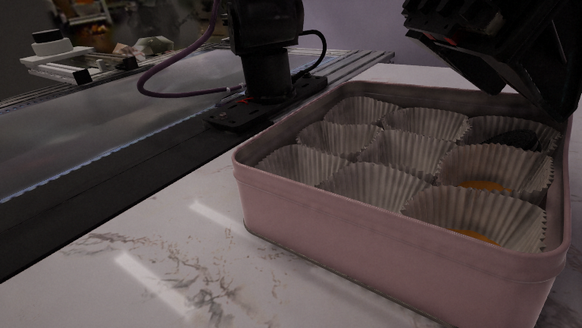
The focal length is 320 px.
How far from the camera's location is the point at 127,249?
0.231 metres

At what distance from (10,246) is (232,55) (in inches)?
24.51

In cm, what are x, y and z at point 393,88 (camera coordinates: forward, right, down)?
(30.6, 9.8, -7.2)

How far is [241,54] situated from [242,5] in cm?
6.2

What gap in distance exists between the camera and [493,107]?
264 millimetres

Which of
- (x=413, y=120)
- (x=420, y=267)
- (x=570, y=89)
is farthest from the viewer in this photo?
(x=413, y=120)

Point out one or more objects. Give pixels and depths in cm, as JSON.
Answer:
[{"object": "pink box", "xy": [391, 268], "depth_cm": 16.2}, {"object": "paper cup", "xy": [403, 155], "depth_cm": 26.5}]

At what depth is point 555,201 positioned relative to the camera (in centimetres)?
17.6

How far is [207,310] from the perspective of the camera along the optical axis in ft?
0.592

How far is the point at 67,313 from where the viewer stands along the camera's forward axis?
0.189 meters

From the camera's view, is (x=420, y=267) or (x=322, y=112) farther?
(x=322, y=112)

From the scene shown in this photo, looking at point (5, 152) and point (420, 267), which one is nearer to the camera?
point (420, 267)

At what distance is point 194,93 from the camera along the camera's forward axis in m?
0.467

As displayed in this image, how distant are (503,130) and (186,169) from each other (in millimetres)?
287

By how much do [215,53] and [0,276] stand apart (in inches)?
27.15

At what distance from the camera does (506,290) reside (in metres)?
0.129

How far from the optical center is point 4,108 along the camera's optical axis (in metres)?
0.586

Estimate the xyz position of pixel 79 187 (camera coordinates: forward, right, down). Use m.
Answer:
(0.310, -0.205, 0.022)
